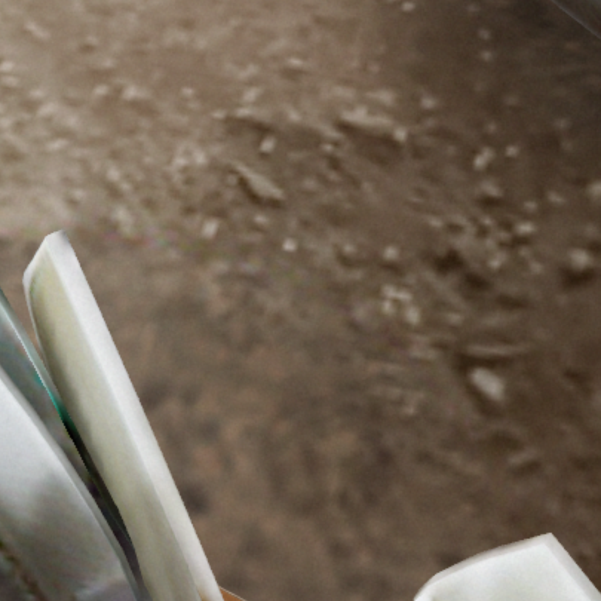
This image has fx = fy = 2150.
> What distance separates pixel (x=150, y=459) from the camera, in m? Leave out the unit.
0.325
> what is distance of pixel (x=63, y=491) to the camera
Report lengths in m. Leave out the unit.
0.342
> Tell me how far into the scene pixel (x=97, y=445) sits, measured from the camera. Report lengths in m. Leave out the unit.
0.346
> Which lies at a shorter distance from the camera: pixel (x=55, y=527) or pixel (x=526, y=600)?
pixel (x=526, y=600)
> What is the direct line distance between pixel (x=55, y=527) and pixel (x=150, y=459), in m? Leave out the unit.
0.030
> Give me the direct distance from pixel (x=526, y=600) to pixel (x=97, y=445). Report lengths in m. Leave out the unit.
0.080
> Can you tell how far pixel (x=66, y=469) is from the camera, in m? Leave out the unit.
0.340
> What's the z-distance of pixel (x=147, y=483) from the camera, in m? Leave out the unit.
0.327
